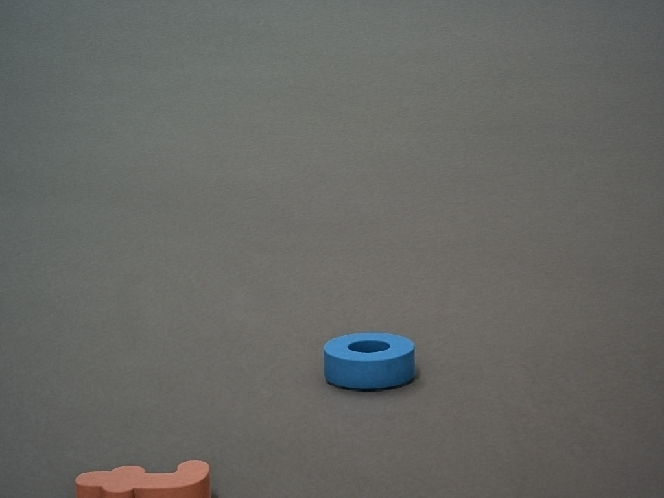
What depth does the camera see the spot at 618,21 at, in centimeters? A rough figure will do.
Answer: 115
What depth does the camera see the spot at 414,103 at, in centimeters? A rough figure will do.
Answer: 96
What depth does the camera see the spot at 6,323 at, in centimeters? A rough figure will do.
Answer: 65
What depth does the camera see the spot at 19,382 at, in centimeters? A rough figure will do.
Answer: 60
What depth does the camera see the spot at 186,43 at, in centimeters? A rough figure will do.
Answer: 113
